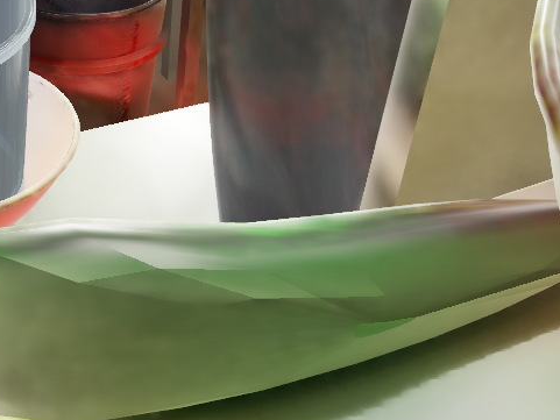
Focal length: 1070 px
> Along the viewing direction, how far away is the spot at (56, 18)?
Estimated at 1977 millimetres.
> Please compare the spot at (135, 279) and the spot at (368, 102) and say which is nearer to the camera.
The spot at (135, 279), it seems.
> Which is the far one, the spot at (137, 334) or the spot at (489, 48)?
The farther one is the spot at (489, 48).
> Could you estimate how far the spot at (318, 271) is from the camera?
It's roughly 226 millimetres from the lens.
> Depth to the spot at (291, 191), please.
621 millimetres.
